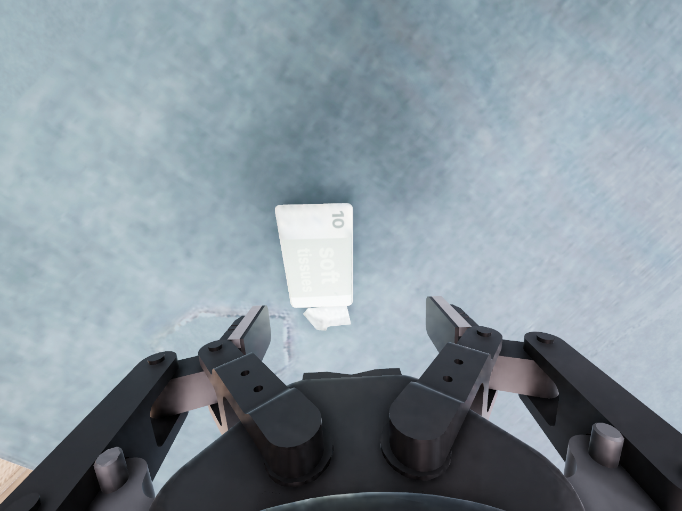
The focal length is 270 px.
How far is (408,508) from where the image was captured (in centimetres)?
2.6

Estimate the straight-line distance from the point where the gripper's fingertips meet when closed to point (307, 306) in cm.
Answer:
6.6

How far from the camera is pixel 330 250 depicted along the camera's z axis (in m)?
0.20

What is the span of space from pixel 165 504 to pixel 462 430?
0.205ft

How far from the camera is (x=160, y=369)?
0.300 ft

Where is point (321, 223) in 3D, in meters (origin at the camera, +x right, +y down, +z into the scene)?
(-0.014, -0.023, 0.193)

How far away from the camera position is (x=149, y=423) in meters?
0.08

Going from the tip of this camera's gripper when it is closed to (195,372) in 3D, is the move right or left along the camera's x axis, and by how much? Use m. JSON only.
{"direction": "left", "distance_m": 0.055}

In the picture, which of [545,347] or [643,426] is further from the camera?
[545,347]

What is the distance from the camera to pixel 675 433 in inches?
2.30

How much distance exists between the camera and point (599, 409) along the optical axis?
0.216 feet

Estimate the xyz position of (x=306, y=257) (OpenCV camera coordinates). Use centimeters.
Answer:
(-2.5, 0.2, 20.0)

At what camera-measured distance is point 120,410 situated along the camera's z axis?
0.243 feet

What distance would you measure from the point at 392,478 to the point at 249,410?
0.03 metres

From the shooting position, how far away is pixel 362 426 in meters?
0.07

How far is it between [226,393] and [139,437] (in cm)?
2.7

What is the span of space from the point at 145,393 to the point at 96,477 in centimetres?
2.2

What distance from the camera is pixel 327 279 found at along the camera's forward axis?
205 millimetres

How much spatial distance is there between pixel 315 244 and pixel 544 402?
14.8 centimetres

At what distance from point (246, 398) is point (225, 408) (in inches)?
0.76

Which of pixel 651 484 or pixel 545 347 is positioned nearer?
pixel 651 484

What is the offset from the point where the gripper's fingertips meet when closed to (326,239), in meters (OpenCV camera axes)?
(-0.014, -0.043, 0.043)

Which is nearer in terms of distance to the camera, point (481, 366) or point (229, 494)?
point (229, 494)

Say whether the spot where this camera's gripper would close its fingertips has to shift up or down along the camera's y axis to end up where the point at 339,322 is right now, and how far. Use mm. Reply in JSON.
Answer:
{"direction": "down", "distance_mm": 23}

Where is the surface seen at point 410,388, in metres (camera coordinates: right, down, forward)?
(0.017, 0.032, 0.065)
